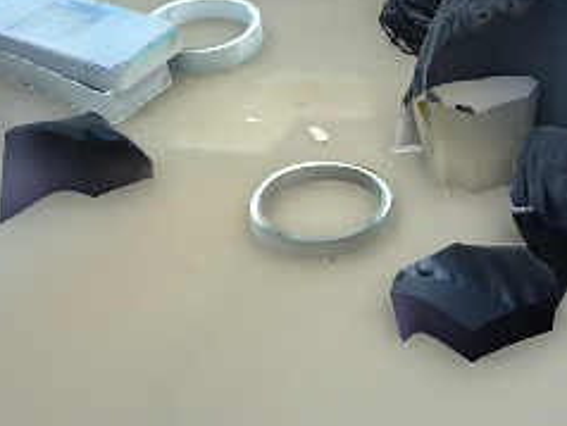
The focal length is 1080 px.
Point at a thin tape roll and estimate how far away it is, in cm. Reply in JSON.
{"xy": [284, 177], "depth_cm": 68.8}
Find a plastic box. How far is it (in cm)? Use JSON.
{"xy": [79, 41], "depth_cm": 75.4}
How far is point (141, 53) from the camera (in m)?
0.744
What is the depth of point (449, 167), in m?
0.682
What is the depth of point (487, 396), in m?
0.562
